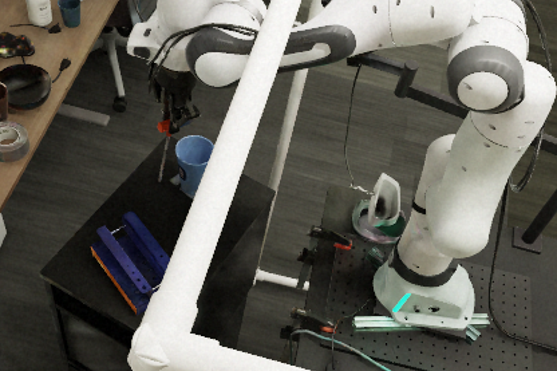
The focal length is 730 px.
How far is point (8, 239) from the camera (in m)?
2.76
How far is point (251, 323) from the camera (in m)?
2.67
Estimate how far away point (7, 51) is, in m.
2.29
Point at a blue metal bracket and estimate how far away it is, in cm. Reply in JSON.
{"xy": [142, 272], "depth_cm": 161.7}
